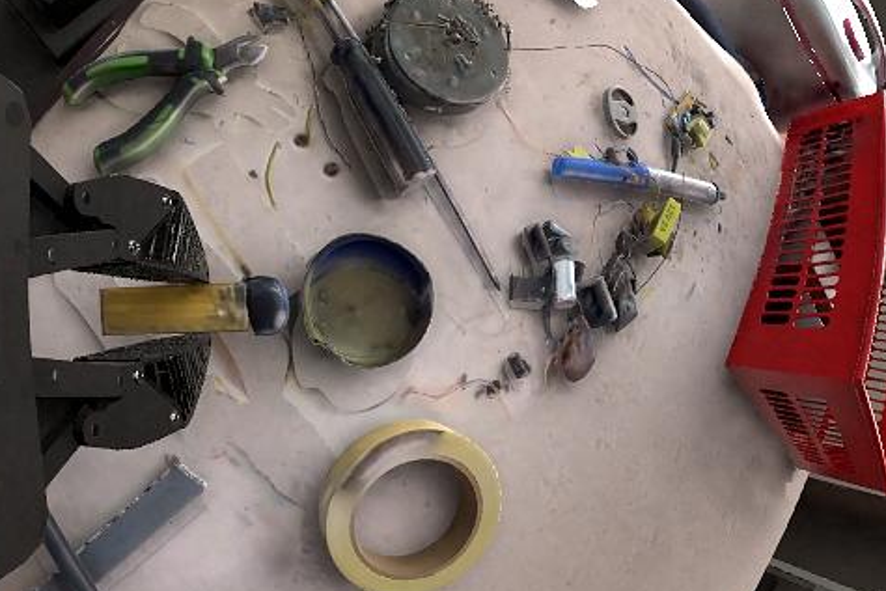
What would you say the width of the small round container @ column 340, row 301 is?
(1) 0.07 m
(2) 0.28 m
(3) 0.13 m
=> 1
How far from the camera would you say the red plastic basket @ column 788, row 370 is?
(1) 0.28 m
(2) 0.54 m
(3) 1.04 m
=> 1
